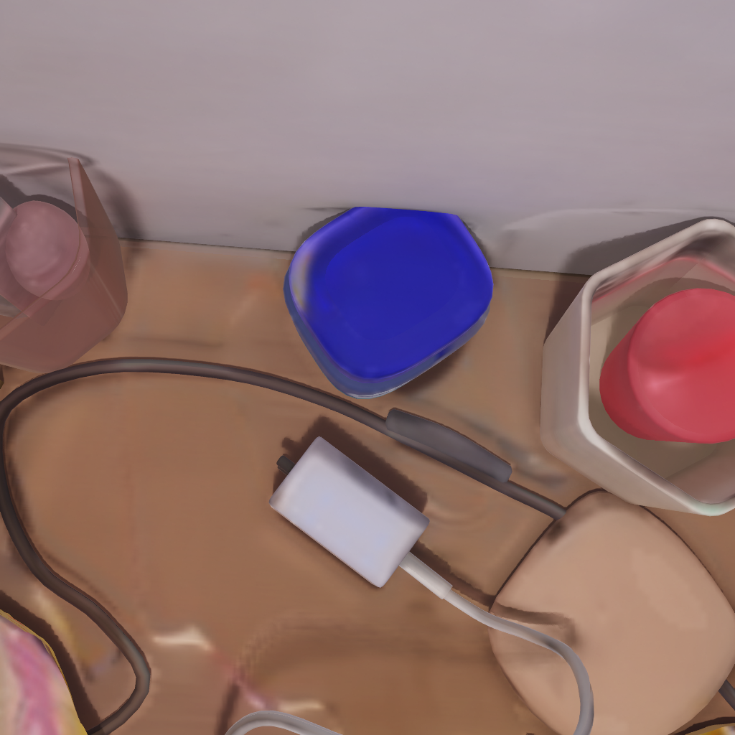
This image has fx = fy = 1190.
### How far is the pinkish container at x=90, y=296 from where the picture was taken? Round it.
about 37 centimetres

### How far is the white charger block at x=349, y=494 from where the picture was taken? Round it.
about 39 centimetres

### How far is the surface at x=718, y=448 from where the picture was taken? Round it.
about 43 centimetres

